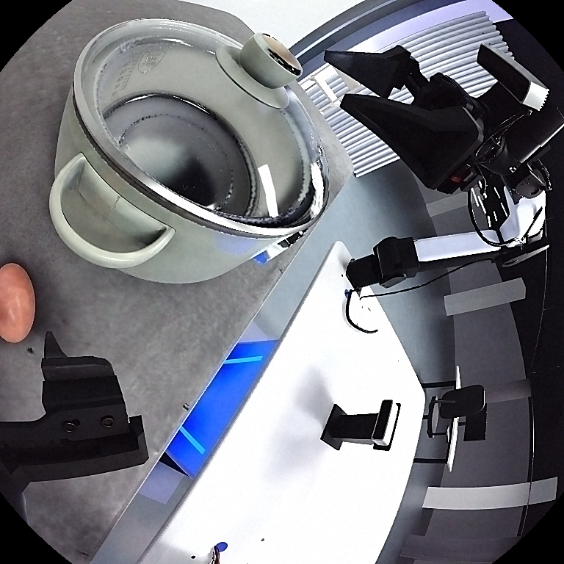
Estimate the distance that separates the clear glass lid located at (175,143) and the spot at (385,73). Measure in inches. 7.8 in
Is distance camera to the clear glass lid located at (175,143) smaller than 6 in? yes
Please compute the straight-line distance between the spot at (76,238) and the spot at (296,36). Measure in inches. 60.0 in
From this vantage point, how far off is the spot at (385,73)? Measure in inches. 5.8 in
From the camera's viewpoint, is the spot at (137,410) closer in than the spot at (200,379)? yes
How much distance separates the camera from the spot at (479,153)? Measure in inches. 5.4 in
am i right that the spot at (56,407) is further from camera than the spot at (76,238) no
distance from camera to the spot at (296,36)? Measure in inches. 32.6 in
